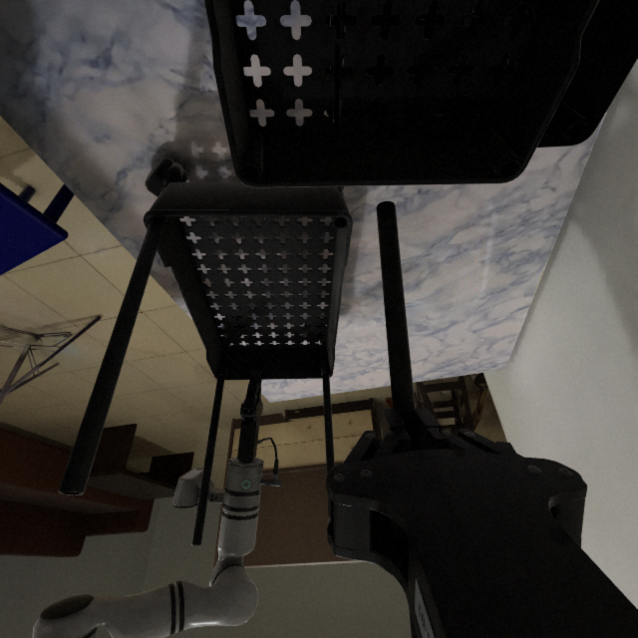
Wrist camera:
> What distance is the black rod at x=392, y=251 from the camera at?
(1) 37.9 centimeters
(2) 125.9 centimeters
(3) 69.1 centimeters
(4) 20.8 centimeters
(4)
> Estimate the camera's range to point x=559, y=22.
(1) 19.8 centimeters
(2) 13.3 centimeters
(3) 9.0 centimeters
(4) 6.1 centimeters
(1)
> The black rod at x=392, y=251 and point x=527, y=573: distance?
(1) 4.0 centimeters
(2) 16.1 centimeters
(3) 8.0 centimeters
(2)
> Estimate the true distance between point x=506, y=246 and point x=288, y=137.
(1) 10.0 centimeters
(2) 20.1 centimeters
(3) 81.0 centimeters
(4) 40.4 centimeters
(4)
